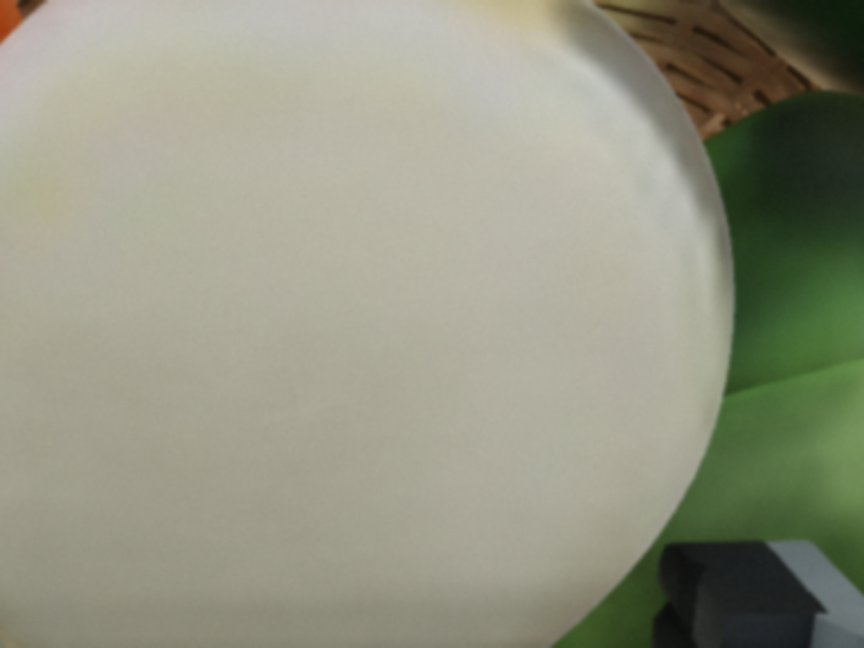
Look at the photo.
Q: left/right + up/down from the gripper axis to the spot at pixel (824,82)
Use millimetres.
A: right: 73 millimetres; up: 52 millimetres
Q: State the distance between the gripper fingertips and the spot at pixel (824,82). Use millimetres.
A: 102 millimetres
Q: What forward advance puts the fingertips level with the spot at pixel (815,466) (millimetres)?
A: 5 millimetres
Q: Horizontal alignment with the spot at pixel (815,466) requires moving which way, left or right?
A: right
